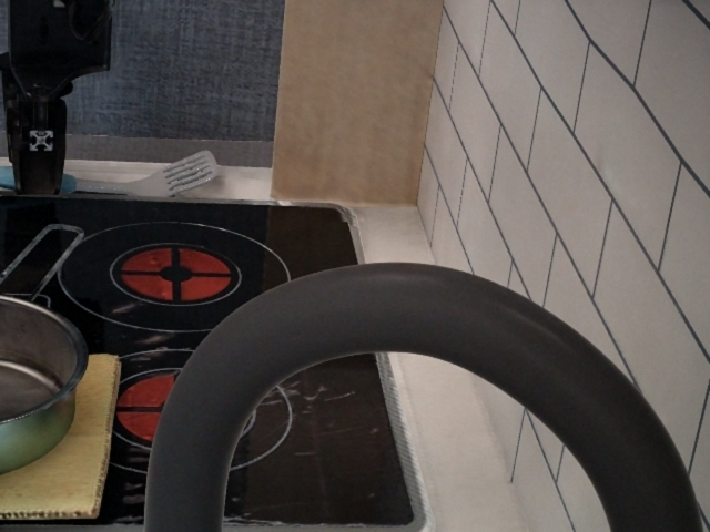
- camera-to-spot at pixel (x=89, y=449) distance: 56.9cm.
- range to the spatula at pixel (x=159, y=185): 79.3cm.
- viewer distance to the spot at pixel (x=611, y=17): 48.8cm.
- the spot at pixel (x=216, y=433) observed depth: 36.4cm.
